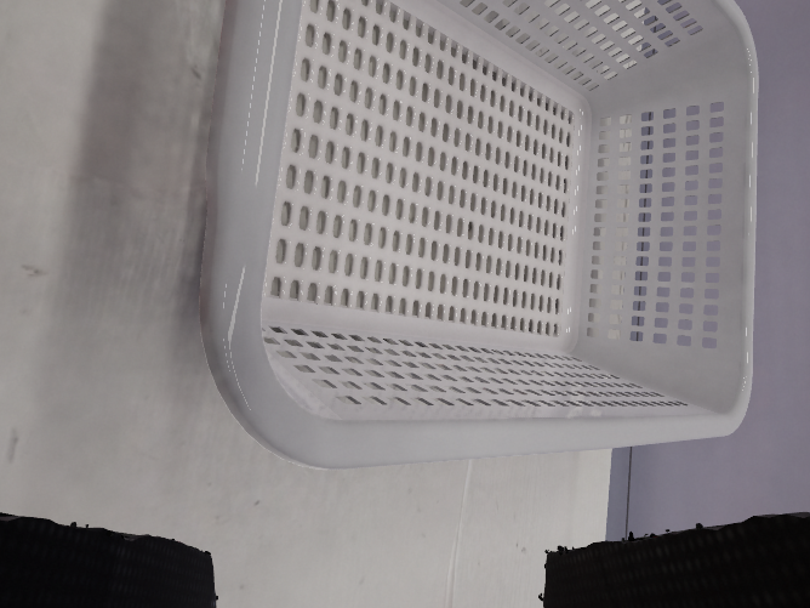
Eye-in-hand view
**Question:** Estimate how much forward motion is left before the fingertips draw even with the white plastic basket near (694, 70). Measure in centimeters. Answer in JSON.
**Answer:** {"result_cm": 30.9}

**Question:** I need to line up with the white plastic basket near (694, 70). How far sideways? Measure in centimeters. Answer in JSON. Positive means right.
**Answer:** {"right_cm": 22.5}

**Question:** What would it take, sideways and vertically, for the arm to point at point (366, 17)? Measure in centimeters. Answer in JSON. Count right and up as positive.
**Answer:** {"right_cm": 0.0, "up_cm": 13.4}

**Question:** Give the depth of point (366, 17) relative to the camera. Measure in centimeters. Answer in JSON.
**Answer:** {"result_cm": 28.7}

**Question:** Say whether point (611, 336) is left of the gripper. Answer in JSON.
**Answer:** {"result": false}

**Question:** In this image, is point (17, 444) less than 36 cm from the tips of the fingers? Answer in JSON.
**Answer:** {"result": true}

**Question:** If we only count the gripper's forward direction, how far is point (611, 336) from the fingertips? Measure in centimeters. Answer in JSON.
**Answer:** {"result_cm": 35.1}

